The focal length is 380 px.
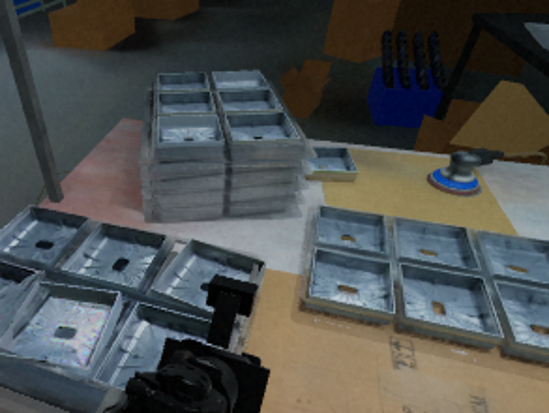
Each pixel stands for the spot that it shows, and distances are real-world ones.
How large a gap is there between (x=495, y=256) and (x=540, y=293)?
0.384ft

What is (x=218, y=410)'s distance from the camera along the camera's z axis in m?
0.206

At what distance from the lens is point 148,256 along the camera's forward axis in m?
0.609

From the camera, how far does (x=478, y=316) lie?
714 millimetres

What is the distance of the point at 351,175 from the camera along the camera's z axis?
1.053 metres

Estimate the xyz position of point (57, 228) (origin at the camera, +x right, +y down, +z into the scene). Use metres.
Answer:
(-0.404, 0.034, 0.632)

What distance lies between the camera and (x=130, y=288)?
513 mm

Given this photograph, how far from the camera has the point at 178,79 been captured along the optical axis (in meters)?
1.099

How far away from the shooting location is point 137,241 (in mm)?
632

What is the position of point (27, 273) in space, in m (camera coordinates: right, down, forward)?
(-0.388, 0.098, 0.512)

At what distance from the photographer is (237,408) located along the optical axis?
32.7 centimetres

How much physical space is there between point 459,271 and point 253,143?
435mm

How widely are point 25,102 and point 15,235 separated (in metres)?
0.284

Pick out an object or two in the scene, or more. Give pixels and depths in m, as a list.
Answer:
- box (527, 310): 0.745 m
- clear tray (265, 186): 0.840 m
